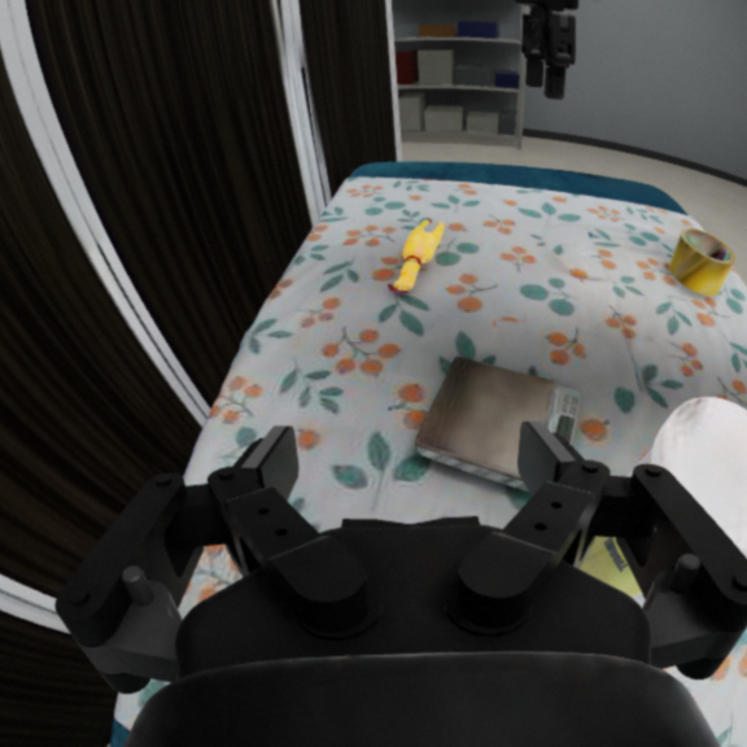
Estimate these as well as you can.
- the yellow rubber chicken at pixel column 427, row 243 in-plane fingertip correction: 2.9 cm right / 10.4 cm up
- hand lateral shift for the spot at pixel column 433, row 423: 2.3 cm right
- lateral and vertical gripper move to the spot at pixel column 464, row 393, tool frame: 5.1 cm right / 3.7 cm down
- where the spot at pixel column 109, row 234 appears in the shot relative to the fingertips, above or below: above
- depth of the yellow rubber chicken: 47.8 cm
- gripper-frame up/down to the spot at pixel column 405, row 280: 5.6 cm up
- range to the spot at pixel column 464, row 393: 33.8 cm
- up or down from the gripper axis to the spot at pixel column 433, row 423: down
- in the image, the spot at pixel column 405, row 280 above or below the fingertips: above
